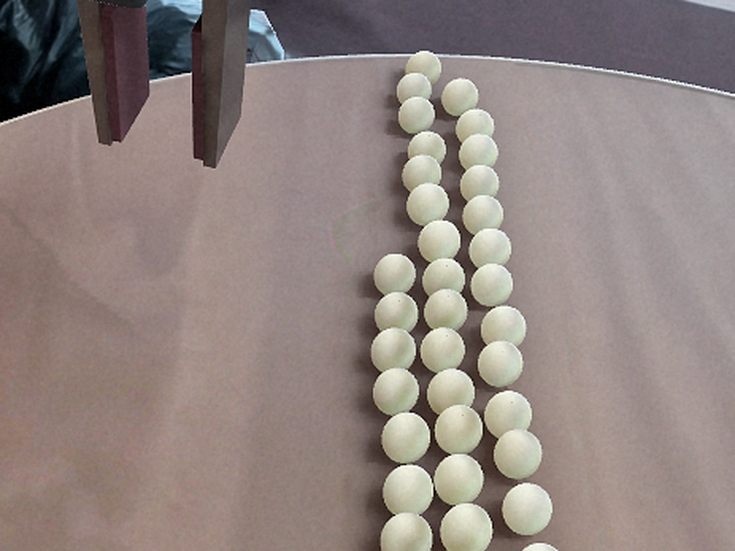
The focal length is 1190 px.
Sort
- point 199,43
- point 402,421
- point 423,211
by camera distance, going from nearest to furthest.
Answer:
point 199,43 → point 402,421 → point 423,211

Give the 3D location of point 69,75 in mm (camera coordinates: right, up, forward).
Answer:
(-183, 123, 726)

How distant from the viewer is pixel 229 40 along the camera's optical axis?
29.7 centimetres

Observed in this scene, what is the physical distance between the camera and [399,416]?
32.4cm

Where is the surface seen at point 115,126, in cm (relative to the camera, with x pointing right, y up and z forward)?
(-6.8, 4.0, 32.0)

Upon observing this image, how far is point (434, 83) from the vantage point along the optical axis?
1.459 ft

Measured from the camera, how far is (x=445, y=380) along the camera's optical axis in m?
0.333

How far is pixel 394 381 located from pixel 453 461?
30 mm

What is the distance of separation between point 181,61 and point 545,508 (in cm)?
49.9

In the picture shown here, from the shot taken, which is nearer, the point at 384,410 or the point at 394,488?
the point at 394,488

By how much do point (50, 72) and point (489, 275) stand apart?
446 millimetres

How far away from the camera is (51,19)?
0.741m

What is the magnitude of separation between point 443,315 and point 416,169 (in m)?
0.064

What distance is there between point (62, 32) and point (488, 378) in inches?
19.21

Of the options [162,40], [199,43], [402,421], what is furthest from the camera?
[162,40]

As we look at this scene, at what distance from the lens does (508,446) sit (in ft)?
1.052

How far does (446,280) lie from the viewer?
1.191 feet

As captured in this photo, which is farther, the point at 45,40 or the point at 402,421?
the point at 45,40

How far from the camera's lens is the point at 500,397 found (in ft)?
1.089

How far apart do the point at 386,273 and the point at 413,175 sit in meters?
0.048

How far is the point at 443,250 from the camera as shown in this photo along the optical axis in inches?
14.75

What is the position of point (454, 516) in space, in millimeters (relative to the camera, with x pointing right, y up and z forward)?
(22, -61, 303)

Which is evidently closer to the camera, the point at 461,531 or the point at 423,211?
the point at 461,531
